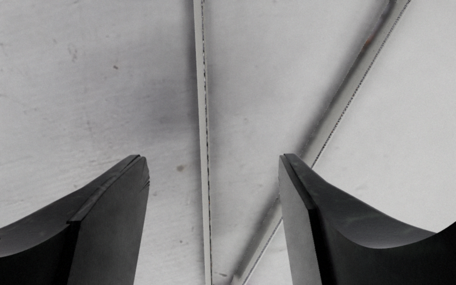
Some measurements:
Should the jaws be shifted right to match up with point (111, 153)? No.
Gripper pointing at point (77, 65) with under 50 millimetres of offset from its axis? No.
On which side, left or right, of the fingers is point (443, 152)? My answer: right.
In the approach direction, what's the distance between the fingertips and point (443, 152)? 44 millimetres forward.
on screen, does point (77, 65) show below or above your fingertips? Point (77, 65) appears above the fingertips in the image.
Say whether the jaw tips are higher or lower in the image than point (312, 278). The jaw tips are higher in the image.
